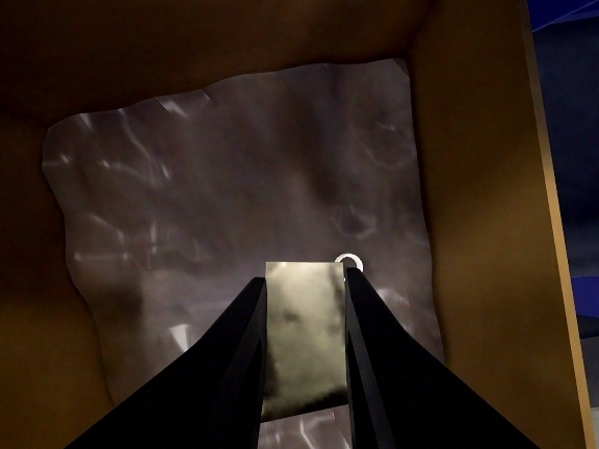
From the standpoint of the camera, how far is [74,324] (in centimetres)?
37.6

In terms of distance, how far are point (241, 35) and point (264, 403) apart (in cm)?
24.7

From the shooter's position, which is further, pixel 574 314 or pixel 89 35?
pixel 89 35

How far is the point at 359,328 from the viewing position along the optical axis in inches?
3.11

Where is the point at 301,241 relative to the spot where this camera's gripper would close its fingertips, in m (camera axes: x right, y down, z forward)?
(0.000, -0.001, 0.292)

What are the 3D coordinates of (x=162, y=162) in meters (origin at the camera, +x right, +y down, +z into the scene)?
(-0.113, -0.052, 0.387)

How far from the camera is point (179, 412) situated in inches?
2.40

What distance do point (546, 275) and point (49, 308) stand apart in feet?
1.095

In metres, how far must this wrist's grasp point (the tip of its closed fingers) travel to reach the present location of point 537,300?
0.145

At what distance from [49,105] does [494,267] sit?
33.2 centimetres

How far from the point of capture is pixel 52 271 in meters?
0.362

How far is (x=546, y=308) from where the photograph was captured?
0.654 ft

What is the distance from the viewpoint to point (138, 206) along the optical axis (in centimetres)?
38.1

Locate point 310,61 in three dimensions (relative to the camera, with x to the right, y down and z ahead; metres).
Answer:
(0.009, -0.130, 0.364)

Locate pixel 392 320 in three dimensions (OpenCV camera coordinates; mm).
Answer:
(16, 17, 79)

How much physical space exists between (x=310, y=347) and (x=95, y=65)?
263 millimetres

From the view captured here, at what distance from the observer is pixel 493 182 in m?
0.240

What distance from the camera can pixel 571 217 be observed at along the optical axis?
25.71 inches

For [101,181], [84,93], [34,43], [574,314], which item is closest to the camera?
[574,314]

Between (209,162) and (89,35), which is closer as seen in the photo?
(89,35)

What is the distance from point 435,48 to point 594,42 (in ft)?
1.634

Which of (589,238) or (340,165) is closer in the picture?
(340,165)

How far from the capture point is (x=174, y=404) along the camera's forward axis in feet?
0.205

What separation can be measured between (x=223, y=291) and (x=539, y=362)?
0.260m

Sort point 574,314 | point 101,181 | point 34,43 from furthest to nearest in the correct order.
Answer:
point 101,181 → point 34,43 → point 574,314

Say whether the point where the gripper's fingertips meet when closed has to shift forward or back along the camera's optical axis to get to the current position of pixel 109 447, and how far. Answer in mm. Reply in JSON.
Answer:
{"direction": "back", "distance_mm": 59}

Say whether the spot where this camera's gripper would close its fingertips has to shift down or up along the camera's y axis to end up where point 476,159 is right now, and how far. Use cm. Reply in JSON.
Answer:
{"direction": "up", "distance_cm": 5.4}
